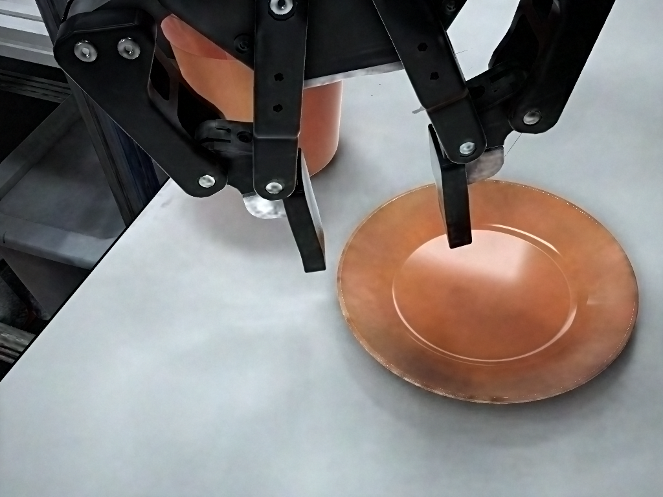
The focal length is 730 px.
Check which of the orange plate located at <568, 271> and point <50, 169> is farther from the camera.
Point <50, 169>.

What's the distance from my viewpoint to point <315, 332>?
10.2 inches.

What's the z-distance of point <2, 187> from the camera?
42.8 inches.

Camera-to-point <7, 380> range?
9.9 inches.

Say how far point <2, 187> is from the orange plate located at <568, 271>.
39.7 inches.

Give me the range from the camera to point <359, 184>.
12.2 inches.

